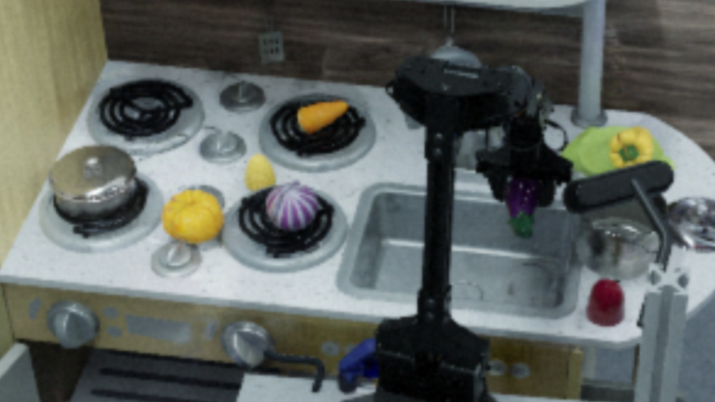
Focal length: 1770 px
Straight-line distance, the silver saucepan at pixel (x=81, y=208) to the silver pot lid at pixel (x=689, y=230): 0.65 m.
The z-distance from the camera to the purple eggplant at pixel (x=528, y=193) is 1.85 m.
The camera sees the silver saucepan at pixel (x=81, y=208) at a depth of 1.90 m.
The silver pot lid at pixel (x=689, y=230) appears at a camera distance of 1.89 m.
